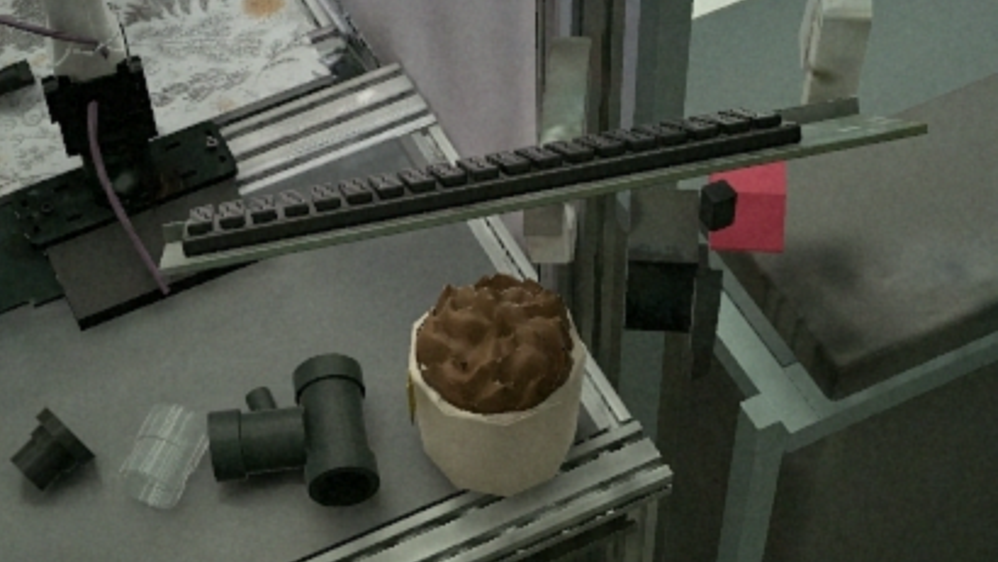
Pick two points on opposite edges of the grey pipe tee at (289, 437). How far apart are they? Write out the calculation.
Real span ≈ 12.5 cm
Edges: (209, 451), (364, 425)
Apparent span = √((364 - 209)² + (451 - 425)²) = 157 px
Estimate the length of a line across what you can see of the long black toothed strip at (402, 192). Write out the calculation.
Real span ≈ 36.2 cm
Edges: (183, 234), (786, 121)
Apparent span = √((786 - 183)² + (234 - 121)²) = 613 px
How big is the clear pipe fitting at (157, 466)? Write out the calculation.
Real span ≈ 8.4 cm
Edges: (141, 500), (187, 408)
Apparent span = √((187 - 141)² + (500 - 408)²) = 103 px
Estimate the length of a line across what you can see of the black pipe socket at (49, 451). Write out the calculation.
Real span ≈ 5.3 cm
Edges: (25, 476), (71, 430)
Apparent span = √((71 - 25)² + (476 - 430)²) = 65 px
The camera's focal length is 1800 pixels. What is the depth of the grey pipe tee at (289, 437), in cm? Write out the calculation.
Distance from the camera = focal length · real span / apparent span = 1800 · 12.5 / 157 = 143.3 cm
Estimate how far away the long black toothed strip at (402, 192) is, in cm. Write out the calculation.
Distance from the camera = focal length · real span / apparent span = 1800 · 36.2 / 613 = 106.3 cm
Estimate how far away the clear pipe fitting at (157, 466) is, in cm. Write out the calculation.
Distance from the camera = focal length · real span / apparent span = 1800 · 8.4 / 103 = 146.8 cm
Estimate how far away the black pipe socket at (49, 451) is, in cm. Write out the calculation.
Distance from the camera = focal length · real span / apparent span = 1800 · 5.3 / 65 = 146.8 cm
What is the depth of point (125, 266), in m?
1.59
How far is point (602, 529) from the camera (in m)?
1.50
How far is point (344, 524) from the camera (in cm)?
143.8
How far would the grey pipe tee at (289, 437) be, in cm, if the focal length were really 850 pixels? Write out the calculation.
Distance from the camera = focal length · real span / apparent span = 850 · 12.5 / 157 = 67.7 cm
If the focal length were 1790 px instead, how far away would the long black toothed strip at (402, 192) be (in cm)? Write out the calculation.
Distance from the camera = focal length · real span / apparent span = 1790 · 36.2 / 613 = 105.7 cm
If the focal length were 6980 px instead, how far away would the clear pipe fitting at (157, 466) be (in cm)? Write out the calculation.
Distance from the camera = focal length · real span / apparent span = 6980 · 8.4 / 103 = 569.2 cm
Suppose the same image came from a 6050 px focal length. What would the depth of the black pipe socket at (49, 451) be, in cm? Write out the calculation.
Distance from the camera = focal length · real span / apparent span = 6050 · 5.3 / 65 = 493.3 cm
